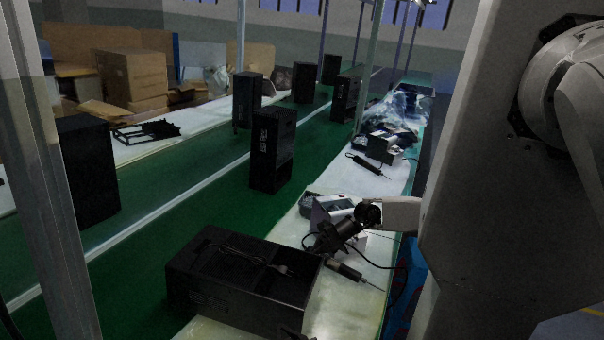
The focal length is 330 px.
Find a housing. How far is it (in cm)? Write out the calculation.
Pixel: (346, 97)
Opposite edges: (340, 123), (348, 74)
Apparent size = √((348 - 340)² + (123 - 74)²) = 50 px
True size ≈ 37.3 cm
Depth = focal length × true size / apparent size = 330 × 37.3 / 50 = 246.2 cm
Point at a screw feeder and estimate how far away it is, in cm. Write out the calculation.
Pixel: (381, 144)
Opposite edges: (367, 142), (402, 154)
Apparent size = √((402 - 367)² + (154 - 142)²) = 37 px
True size ≈ 21.0 cm
Depth = focal length × true size / apparent size = 330 × 21.0 / 37 = 187.3 cm
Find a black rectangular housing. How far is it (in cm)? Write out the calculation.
Pixel: (214, 266)
Opposite edges: (168, 261), (316, 303)
Apparent size = √((316 - 168)² + (303 - 261)²) = 154 px
True size ≈ 37.2 cm
Depth = focal length × true size / apparent size = 330 × 37.2 / 154 = 79.7 cm
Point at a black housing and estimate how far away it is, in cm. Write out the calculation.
Pixel: (280, 139)
Opposite edges: (266, 193), (275, 105)
Apparent size = √((275 - 266)² + (193 - 105)²) = 88 px
True size ≈ 39.5 cm
Depth = focal length × true size / apparent size = 330 × 39.5 / 88 = 148.1 cm
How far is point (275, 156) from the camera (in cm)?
140.6
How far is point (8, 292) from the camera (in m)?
0.88
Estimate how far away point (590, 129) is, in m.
0.28
